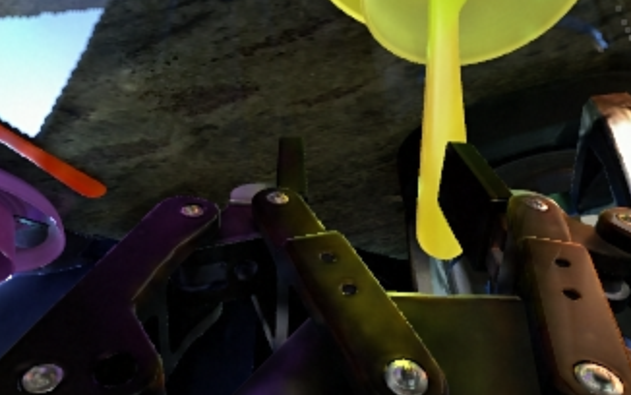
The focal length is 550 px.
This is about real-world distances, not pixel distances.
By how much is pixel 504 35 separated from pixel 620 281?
0.12m

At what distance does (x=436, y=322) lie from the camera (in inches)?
3.70

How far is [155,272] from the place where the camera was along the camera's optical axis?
0.321ft

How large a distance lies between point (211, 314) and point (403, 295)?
4.5cm

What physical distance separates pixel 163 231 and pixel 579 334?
74 mm

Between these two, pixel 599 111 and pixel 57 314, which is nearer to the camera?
pixel 57 314

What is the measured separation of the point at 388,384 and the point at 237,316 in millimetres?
522

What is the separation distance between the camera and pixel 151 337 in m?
0.10

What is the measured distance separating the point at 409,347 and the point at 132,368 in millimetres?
39

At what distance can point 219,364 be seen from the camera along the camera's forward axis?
557 millimetres

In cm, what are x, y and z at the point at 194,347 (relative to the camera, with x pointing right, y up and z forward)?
(-11.8, -14.4, 54.4)

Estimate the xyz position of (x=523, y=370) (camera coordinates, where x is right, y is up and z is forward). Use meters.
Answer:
(0.031, -0.026, 0.086)

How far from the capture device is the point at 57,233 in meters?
0.48

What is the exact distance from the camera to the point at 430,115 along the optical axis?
0.21 meters

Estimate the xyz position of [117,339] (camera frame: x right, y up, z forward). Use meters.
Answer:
(-0.029, -0.021, 0.082)

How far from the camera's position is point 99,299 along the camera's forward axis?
0.293 feet

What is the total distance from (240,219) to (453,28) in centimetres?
13.0

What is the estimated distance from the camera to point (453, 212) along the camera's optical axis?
160mm

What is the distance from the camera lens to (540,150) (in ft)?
1.22
